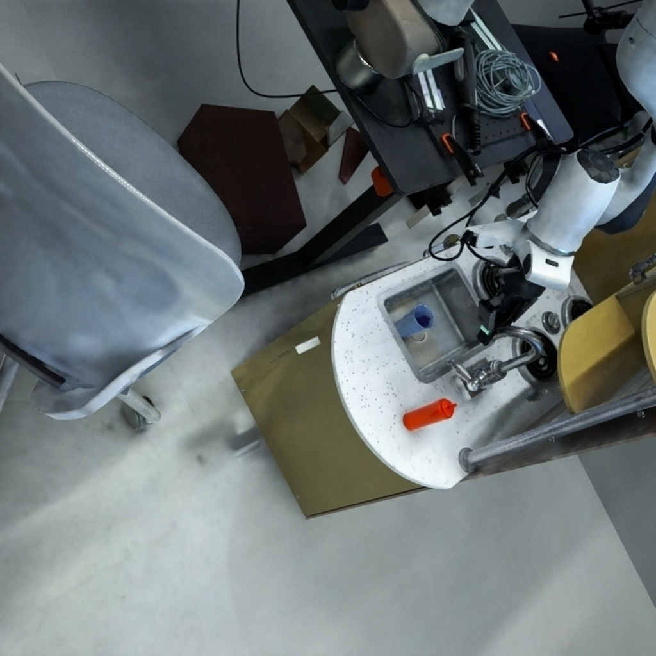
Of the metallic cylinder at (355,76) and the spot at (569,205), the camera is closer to the spot at (569,205).
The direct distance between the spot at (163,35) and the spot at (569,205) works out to 1.39 m.
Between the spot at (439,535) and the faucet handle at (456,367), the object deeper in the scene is the spot at (439,535).
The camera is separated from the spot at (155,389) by 1.60 m.
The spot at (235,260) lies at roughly 1.28 m from the camera.
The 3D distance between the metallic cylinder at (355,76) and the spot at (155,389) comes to 0.81 m.
